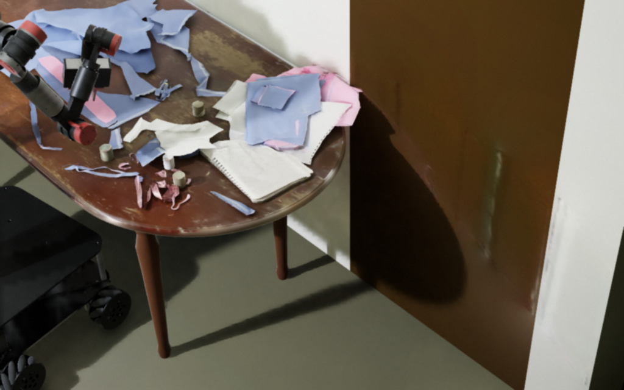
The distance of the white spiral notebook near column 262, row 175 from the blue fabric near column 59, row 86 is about 0.86 m.
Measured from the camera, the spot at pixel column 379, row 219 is 3.89 m away.
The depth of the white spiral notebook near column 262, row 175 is 3.36 m.
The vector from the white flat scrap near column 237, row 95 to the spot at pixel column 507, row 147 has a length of 0.93 m.
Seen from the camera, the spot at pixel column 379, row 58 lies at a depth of 3.48 m.
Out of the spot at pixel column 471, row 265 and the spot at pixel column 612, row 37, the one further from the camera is the spot at pixel column 471, row 265.
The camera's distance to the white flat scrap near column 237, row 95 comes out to 3.65 m.
